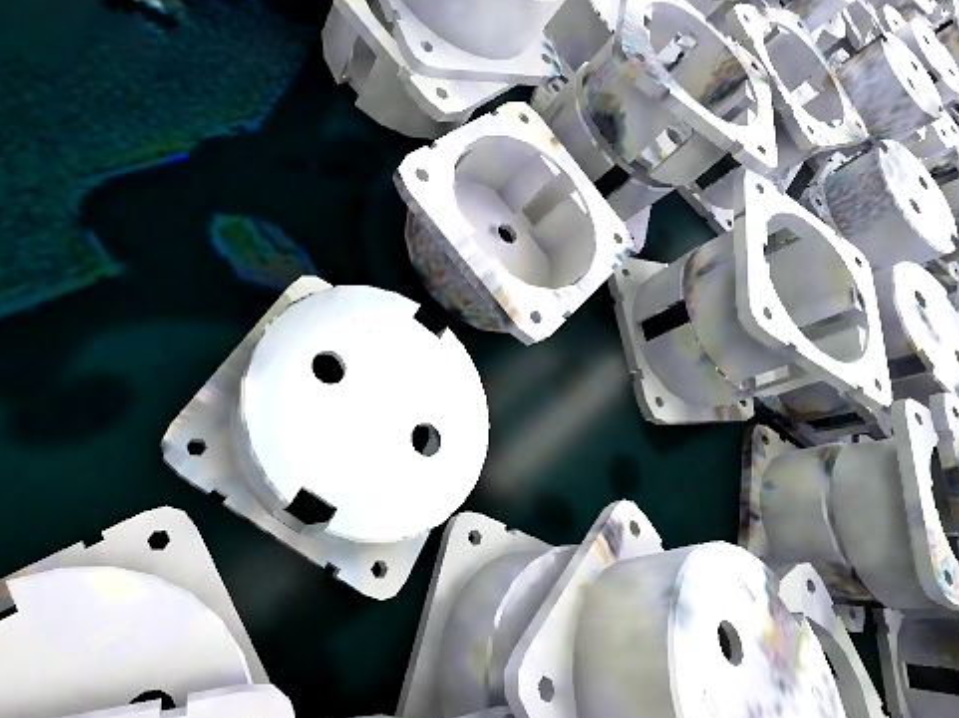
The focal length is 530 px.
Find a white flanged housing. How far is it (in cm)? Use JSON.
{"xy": [800, 282], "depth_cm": 13.8}
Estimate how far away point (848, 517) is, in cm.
12.3
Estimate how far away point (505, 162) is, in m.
0.12
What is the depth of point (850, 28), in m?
0.26
